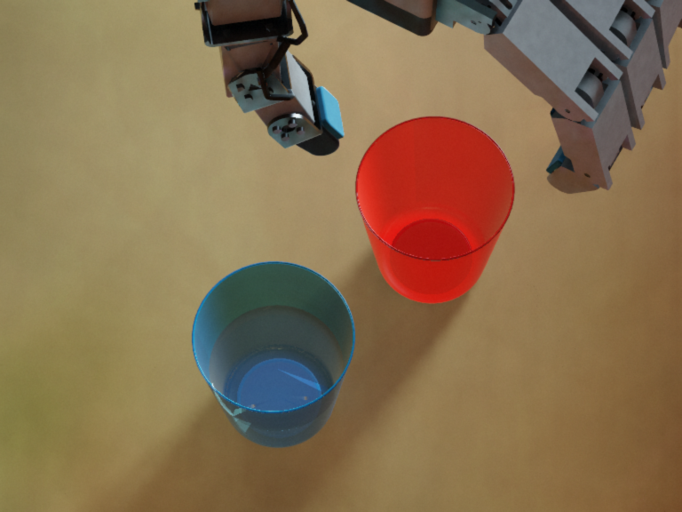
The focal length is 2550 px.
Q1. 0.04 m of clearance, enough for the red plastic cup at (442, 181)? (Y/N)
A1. N

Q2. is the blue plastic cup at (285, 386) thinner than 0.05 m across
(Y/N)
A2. N

